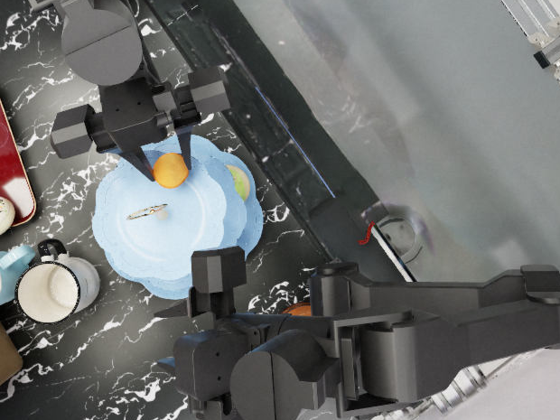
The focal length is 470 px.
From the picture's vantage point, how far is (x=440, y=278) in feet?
2.622

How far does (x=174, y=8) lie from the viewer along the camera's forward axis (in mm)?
790

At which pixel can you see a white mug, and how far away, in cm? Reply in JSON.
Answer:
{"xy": [44, 303], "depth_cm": 73.8}

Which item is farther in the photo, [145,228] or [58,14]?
[58,14]

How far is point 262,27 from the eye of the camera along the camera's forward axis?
2.598 ft

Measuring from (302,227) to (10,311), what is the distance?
488 mm

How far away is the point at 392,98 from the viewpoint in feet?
2.618

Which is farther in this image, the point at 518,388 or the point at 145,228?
the point at 518,388

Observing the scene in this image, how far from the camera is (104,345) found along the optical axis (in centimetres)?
78.0

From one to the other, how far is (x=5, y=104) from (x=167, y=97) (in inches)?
19.67

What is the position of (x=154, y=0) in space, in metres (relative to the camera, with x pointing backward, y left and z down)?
(-0.789, 0.211, -0.351)

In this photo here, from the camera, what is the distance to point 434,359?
378 millimetres

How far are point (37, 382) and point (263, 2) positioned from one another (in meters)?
0.724

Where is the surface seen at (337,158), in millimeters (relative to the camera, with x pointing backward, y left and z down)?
(-794, -97, -87)

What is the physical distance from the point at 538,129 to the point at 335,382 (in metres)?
0.666

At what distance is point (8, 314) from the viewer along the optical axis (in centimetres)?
77.6

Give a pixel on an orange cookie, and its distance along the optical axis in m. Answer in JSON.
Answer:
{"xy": [166, 177], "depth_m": 0.550}

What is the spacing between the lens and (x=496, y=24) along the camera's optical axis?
0.804m

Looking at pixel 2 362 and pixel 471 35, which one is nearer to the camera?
pixel 2 362
